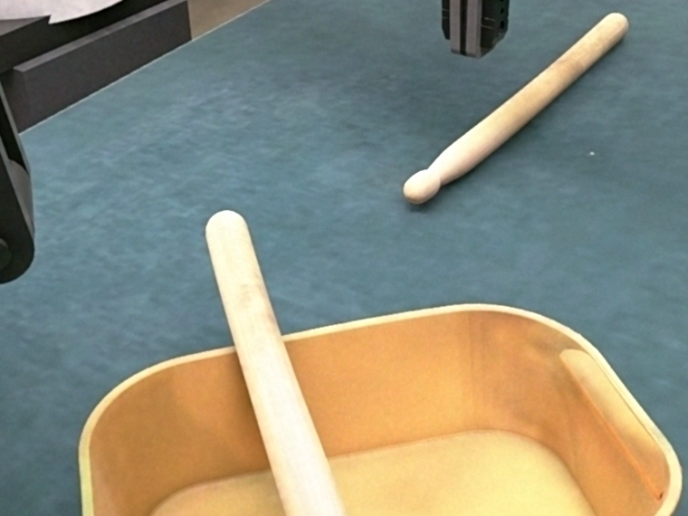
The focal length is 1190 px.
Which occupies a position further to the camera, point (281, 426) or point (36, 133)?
point (36, 133)

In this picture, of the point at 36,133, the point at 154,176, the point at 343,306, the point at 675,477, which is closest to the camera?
the point at 675,477

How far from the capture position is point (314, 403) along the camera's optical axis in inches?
15.89

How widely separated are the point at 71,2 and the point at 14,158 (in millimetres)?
576

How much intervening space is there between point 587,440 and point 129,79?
1.323 ft

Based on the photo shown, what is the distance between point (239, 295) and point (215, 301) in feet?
0.393

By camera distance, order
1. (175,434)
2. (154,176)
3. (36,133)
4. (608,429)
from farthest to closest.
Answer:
(36,133) → (154,176) → (175,434) → (608,429)

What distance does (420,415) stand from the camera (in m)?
0.415

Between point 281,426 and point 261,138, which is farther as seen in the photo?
point 261,138

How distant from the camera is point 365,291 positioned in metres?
0.508

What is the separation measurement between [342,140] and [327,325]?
16.0 cm

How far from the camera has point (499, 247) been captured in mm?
533

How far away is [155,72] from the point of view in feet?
2.300

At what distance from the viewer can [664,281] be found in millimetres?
507

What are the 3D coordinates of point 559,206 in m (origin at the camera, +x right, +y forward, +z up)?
(0.101, 0.560, 0.024)

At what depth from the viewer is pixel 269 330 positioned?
372 millimetres

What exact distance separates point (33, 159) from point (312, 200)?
0.509ft

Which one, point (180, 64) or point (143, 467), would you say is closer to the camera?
point (143, 467)

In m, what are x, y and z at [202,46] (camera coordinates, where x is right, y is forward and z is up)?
(-0.087, 0.731, 0.130)

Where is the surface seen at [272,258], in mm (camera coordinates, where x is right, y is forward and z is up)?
(-32, 532, 0)

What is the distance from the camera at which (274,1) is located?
789 millimetres

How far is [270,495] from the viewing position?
1.312 feet

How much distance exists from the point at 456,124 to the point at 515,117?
3.5cm
